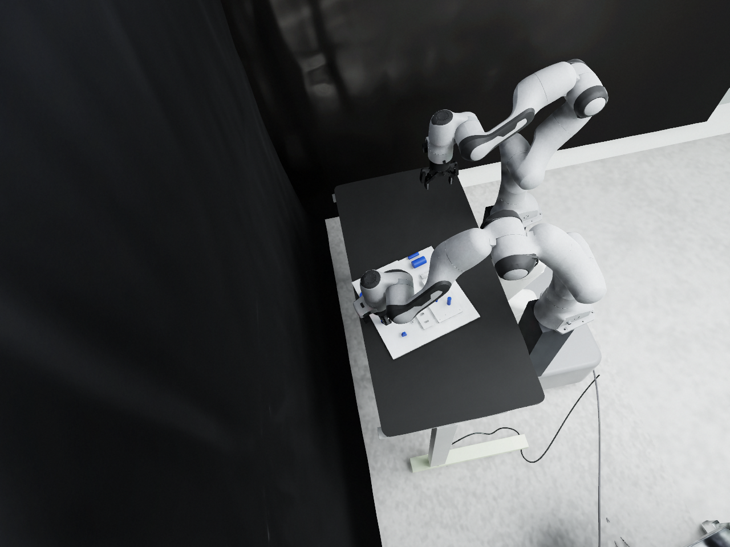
**Question:** distance from camera to pixel (438, 200)? I need it in m. Reply in plain English.
**Answer:** Seen from the camera, pixel (438, 200) lies at a depth of 2.13 meters.

**Question:** Which of pixel (477, 305) and pixel (649, 523) is the camera farther from? Reply in plain English.
**Answer:** For pixel (477, 305) versus pixel (649, 523), the deeper object is pixel (649, 523).

**Question:** Where along the depth axis is pixel (376, 425), counting from the camera? I need it in m. Reply in plain English.
**Answer:** The distance between the camera and pixel (376, 425) comes out to 2.55 meters.

**Question:** Determine whether pixel (556, 118) is positioned farther from the camera than pixel (520, 439).
**Answer:** no

**Question:** From the camera, how far is pixel (366, 326)? I need it in m. Reply in plain English.
**Answer:** In this image, the depth of pixel (366, 326) is roughly 1.83 meters.

**Question:** I'm wondering how far pixel (520, 439) is from pixel (366, 326). I need it in m. Reply in plain English.
**Answer:** The direct distance between pixel (366, 326) and pixel (520, 439) works out to 1.19 meters.

**Question:** What's the 3D distance pixel (649, 523) to pixel (376, 425)? I need it in m. Reply in plain English.
**Answer:** Going straight from pixel (649, 523) to pixel (376, 425) covers 1.39 meters.

**Question:** Compute the norm of the vector from pixel (556, 118) to pixel (477, 305). I need it in m. Reply in plain English.
**Answer:** The distance separating pixel (556, 118) and pixel (477, 305) is roughly 0.74 meters.

